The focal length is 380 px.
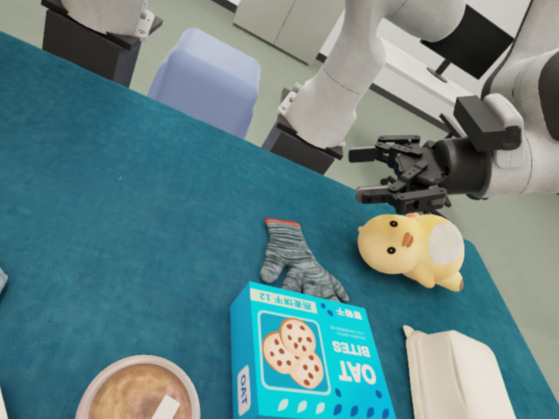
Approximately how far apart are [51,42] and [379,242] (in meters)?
0.732

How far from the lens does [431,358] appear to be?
0.506m

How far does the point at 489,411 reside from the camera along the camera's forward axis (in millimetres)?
444

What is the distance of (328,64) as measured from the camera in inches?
30.56

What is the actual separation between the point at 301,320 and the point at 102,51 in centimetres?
66.3

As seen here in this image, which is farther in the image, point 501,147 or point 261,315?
point 501,147

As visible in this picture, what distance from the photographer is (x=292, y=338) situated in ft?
1.287

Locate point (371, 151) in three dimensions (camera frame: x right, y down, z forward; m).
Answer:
(0.132, -0.083, 0.538)

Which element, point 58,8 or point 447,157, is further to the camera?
point 58,8

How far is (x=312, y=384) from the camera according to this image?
366mm

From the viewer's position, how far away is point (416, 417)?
1.508 feet

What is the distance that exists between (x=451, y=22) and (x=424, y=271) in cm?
46.0

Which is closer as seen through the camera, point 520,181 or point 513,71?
point 520,181

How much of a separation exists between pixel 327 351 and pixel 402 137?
321 millimetres

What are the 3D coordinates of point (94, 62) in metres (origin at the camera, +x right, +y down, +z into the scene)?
(-0.373, -0.297, 0.761)

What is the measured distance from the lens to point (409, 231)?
590 mm

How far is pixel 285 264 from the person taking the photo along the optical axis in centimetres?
53.6
